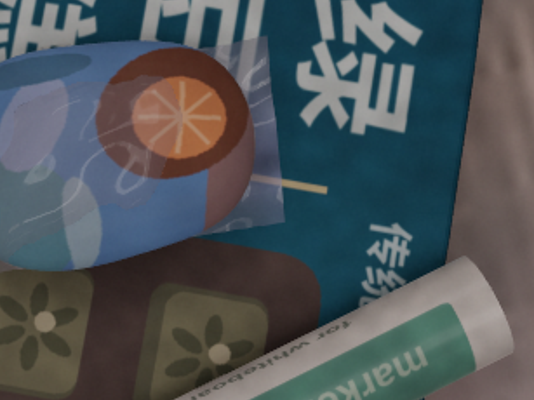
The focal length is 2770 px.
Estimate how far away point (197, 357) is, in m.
0.442
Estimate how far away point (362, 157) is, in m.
0.451
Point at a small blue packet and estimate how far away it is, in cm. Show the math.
Location: (133, 145)
Edges: (64, 47), (93, 265)
Apparent size = √((93 - 64)² + (265 - 47)²) = 220 px
Real size ≈ 3.6 cm
Distance from the camera = focal length · real size / apparent size = 2770 · 3.6 / 220 = 45.3 cm
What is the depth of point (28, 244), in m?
0.438
